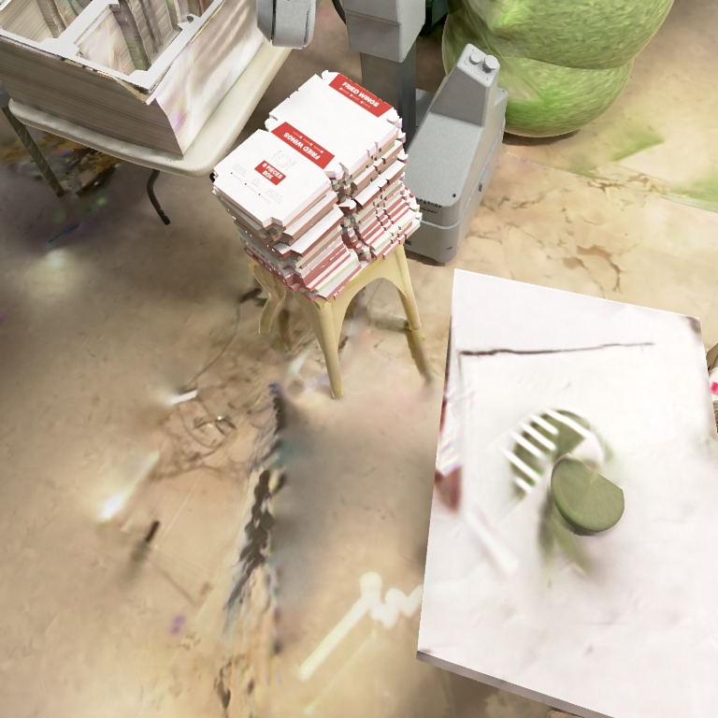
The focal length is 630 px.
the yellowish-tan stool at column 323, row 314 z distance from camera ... 1.7 meters
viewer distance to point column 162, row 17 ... 1.6 meters
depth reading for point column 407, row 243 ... 2.1 meters
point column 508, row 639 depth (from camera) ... 1.0 meters
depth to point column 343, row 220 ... 1.4 meters
